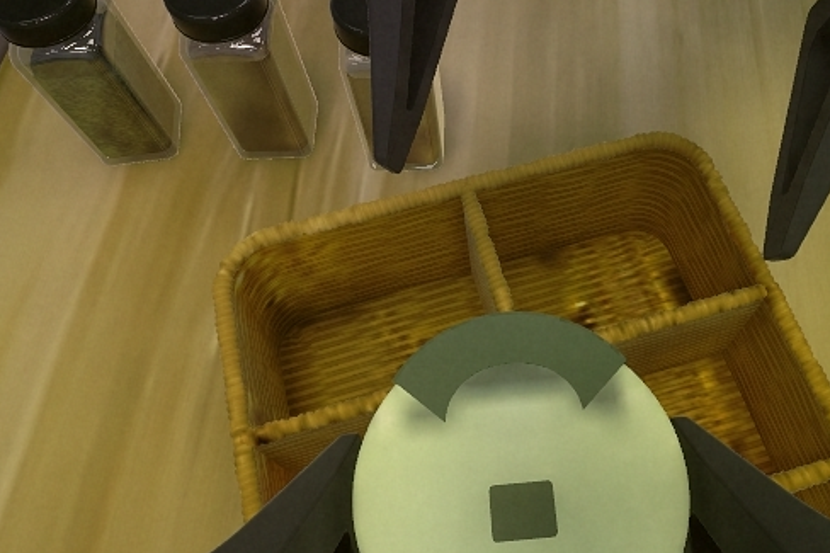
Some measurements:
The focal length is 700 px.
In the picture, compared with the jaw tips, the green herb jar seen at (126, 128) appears higher.
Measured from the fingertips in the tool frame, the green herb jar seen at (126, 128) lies 19.1 cm left, 2.7 cm down and 27.5 cm forward.
